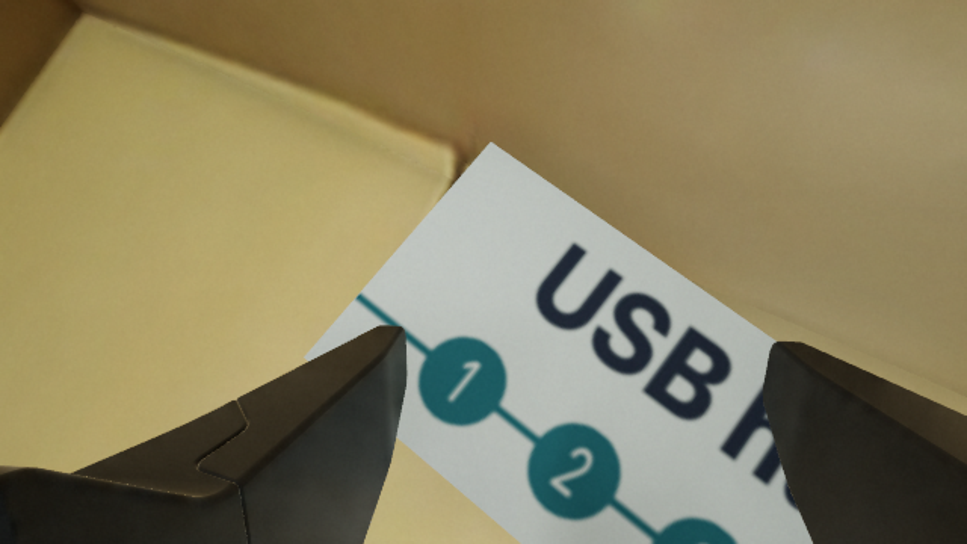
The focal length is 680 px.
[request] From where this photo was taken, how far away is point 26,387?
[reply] About 0.213 metres
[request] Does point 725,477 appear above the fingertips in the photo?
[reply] No
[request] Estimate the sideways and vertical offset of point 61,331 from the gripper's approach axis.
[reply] 0.157 metres left and 0.045 metres down
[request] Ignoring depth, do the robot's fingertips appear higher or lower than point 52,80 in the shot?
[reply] Lower
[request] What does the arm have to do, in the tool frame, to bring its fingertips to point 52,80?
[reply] 0.182 metres left, 0.027 metres up and 0.146 metres forward
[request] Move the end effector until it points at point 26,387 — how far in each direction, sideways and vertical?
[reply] 0.165 metres left and 0.059 metres down
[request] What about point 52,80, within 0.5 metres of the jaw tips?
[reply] Yes
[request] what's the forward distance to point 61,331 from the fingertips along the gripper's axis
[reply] About 0.089 metres
